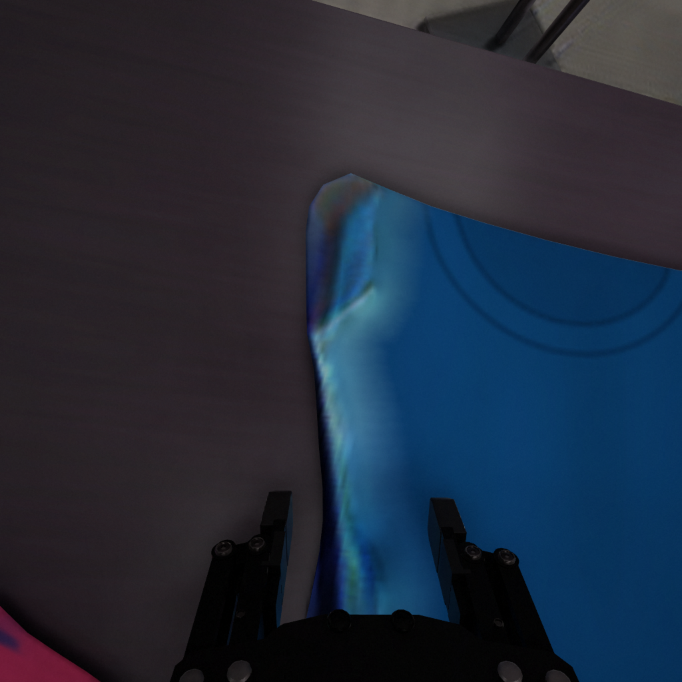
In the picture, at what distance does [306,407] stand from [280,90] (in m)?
0.145

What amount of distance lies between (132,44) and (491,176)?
0.573ft

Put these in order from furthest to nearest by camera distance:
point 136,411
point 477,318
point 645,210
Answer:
point 645,210, point 477,318, point 136,411

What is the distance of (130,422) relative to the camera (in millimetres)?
190

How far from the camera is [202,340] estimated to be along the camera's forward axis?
20.0 cm

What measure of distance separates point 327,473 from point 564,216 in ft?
0.566

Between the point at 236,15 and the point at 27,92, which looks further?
the point at 236,15

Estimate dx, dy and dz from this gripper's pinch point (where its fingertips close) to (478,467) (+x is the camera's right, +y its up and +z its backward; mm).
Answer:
(52, 8, -31)

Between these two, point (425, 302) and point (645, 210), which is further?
point (645, 210)

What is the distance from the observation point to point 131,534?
185mm

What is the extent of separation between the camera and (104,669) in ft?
0.584

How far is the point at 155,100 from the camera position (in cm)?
20.9

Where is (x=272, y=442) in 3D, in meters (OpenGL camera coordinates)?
(-0.029, -0.042, -0.200)

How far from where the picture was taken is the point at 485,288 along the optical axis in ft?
0.712

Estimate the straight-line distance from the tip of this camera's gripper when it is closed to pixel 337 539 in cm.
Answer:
3.0

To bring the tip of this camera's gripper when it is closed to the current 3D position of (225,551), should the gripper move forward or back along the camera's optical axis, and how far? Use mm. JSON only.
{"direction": "back", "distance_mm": 34}

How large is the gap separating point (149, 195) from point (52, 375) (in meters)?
0.083

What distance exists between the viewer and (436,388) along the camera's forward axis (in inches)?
8.13

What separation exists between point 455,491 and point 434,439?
2.3cm

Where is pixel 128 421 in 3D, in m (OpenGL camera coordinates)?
(-0.084, -0.032, -0.190)

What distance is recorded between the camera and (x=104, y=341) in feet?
0.630

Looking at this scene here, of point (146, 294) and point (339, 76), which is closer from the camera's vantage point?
point (146, 294)

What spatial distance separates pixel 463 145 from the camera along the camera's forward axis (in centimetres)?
23.6

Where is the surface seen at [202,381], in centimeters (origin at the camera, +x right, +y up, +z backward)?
(-5.7, -1.7, -19.8)

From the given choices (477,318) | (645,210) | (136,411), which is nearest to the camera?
(136,411)

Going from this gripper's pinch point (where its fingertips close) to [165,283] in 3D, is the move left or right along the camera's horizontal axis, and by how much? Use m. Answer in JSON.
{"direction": "left", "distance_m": 0.080}

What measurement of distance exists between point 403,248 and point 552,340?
0.264 feet
